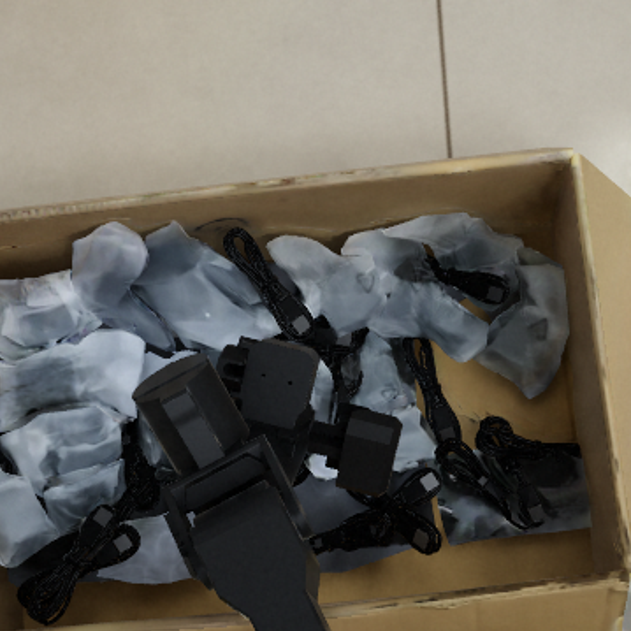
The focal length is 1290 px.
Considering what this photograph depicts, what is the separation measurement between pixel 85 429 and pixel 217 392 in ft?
0.690

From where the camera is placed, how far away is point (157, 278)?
1.038 meters

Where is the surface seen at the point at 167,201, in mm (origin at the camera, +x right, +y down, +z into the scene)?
(-109, -84, 964)

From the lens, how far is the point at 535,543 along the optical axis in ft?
3.481

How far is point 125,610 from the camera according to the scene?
3.551 ft

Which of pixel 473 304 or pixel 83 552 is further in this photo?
pixel 473 304

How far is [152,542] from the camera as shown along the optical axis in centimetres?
103.8

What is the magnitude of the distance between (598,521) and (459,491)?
124mm

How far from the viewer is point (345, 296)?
3.424 feet

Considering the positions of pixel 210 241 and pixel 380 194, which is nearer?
pixel 380 194

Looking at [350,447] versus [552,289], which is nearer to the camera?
[350,447]

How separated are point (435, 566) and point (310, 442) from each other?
7.31 inches

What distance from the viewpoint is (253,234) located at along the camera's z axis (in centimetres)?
106.0

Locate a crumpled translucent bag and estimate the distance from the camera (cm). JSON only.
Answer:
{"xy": [88, 378], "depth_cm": 102.4}

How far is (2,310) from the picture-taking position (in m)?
1.004

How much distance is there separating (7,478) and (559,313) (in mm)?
462

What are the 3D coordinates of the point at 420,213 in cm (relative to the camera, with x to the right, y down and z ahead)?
(8.4, -8.1, 103.8)

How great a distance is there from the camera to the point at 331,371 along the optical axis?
1077mm
